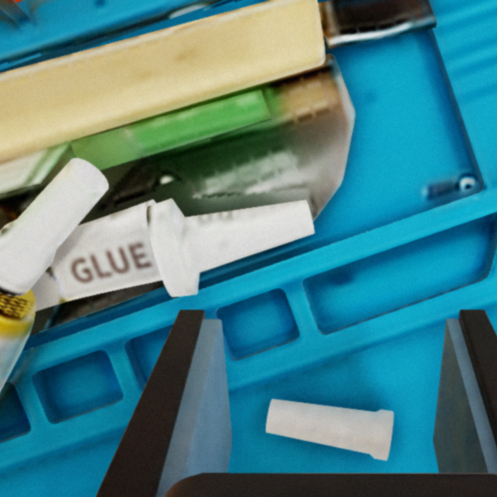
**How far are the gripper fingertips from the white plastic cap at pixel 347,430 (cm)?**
1.9 cm

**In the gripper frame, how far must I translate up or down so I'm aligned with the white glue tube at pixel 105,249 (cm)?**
up by 1.8 cm

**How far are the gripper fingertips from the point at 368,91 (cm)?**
6.1 cm

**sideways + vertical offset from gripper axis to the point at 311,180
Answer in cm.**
left by 0.4 cm / up by 2.5 cm

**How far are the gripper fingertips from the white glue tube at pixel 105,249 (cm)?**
4.9 cm

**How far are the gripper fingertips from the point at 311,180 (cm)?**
4.1 cm

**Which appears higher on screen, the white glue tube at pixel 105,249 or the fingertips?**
the white glue tube at pixel 105,249

